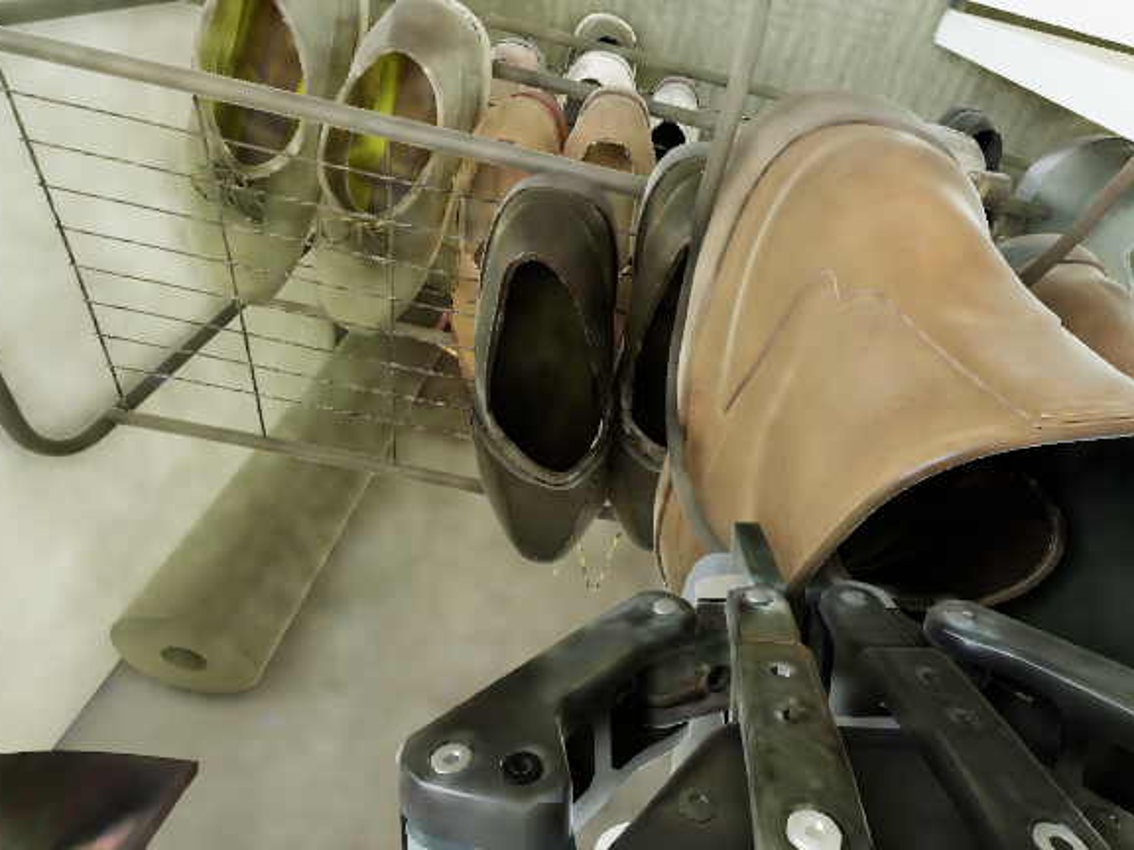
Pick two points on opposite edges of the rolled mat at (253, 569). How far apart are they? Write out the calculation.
Physical span ≈ 12.1 cm
Opposite edges: (187, 533), (302, 597)
Span in the image = sqrt((302 - 187)^2 + (597 - 533)^2) = 132 px
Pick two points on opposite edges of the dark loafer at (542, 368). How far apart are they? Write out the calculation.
Physical span ≈ 8.3 cm
Opposite edges: (474, 367), (614, 370)
Span in the image = sqrt((614 - 474)^2 + (370 - 367)^2) = 140 px
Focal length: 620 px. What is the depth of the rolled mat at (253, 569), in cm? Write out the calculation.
Depth = focal length * physical span / span in the image = 620 * 12.1 / 132 = 56.8 cm
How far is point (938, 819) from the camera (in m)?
0.075
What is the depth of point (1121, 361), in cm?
29.0
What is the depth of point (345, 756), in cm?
58.2
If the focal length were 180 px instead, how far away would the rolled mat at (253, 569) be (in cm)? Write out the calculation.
Depth = focal length * physical span / span in the image = 180 * 12.1 / 132 = 16.5 cm
